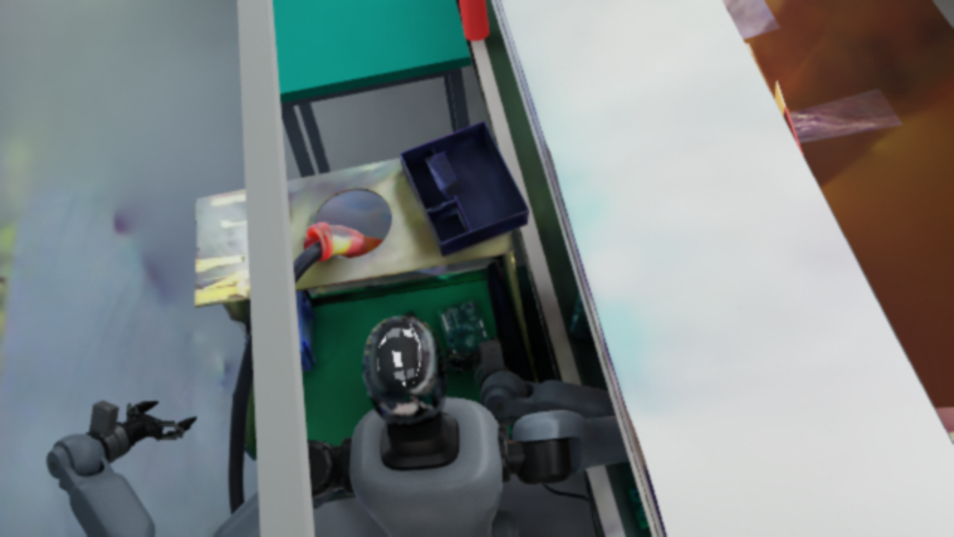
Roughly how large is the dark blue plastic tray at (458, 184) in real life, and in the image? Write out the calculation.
Actual span ≈ 20.2 cm
Edge pixels: (420, 209), (507, 168)
Span in pixels = sqrt((507 - 420)^2 + (209 - 168)^2) = 96 px
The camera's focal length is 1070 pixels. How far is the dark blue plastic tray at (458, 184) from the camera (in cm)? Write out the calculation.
Distance = focal length * actual span / span in pixels = 1070 * 20.2 / 96 = 225.1 cm
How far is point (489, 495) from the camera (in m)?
1.88
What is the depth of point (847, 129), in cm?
281.9
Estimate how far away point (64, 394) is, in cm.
364.5
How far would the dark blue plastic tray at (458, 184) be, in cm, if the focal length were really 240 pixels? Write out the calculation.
Distance = focal length * actual span / span in pixels = 240 * 20.2 / 96 = 50.5 cm
